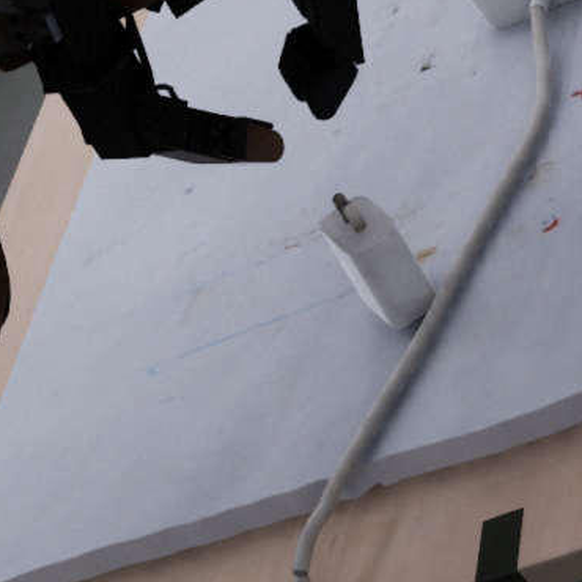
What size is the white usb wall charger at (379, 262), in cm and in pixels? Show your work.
Real size ≈ 7.0 cm
Edge pixels: (338, 193), (414, 320)
Apparent size = √((414 - 338)² + (320 - 193)²) = 148 px
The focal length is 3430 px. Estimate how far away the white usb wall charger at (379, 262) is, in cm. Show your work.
Depth = focal length × real size / apparent size = 3430 × 7.0 / 148 = 162.2 cm
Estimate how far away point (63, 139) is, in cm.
204.5
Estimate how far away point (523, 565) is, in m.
1.476
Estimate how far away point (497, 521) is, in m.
1.509
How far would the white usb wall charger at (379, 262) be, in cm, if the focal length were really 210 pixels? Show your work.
Depth = focal length × real size / apparent size = 210 × 7.0 / 148 = 9.9 cm
